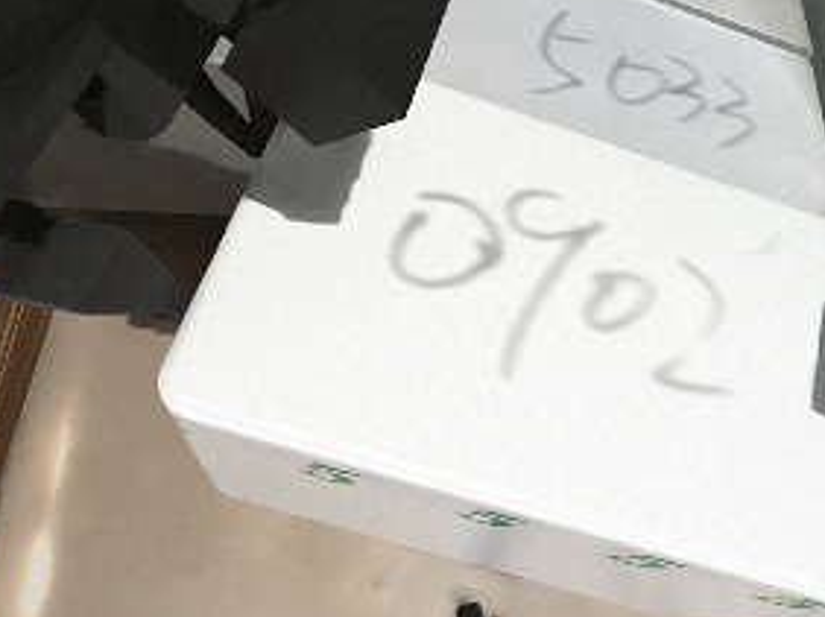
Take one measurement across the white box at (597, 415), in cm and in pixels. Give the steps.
Real size ~ 18.4 cm
Endpoints: (551, 584), (667, 164)
Apparent size = sqrt((667 - 551)**2 + (584 - 164)**2) = 436 px
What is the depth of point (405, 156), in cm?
20.8
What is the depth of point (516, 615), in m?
0.51
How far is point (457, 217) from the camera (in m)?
0.20
